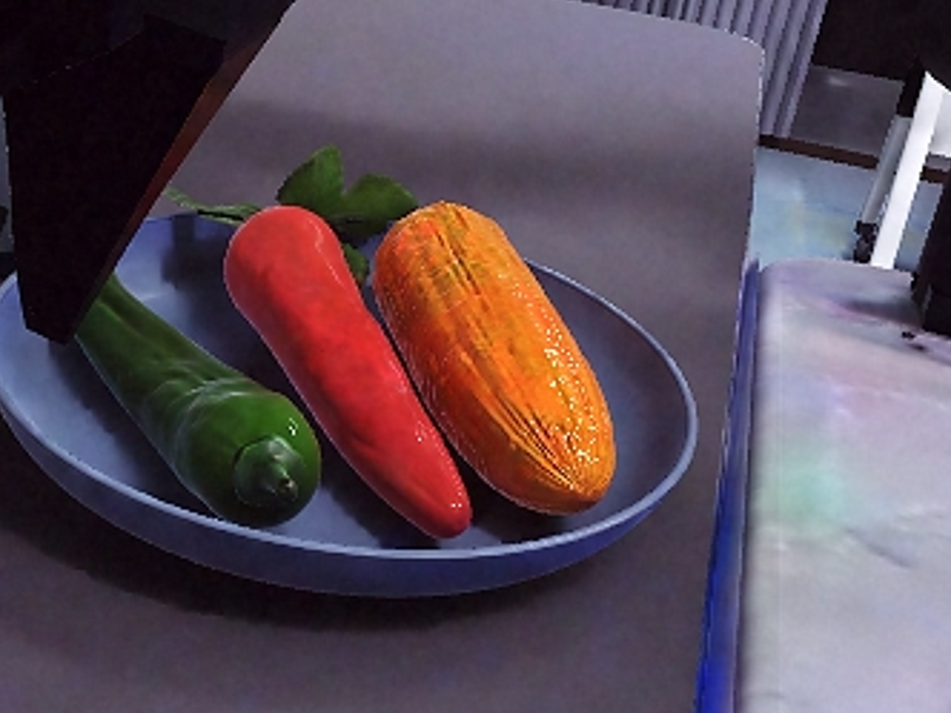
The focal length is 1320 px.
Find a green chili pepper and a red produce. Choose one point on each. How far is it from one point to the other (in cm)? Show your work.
Green chili pepper: at (167, 385), depth: about 33.9 cm
Red produce: at (348, 382), depth: about 34.8 cm
Gap across the image: about 4.7 cm
Depth gap = 34.8 - 33.9 = 0.9 cm
Distance = sqrt(gap across the image^2 + depth gap^2) = sqrt(4.7^2 + 0.9^2) = 4.8 cm
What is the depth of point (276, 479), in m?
0.284
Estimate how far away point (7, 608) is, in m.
0.300
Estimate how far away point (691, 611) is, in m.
0.330
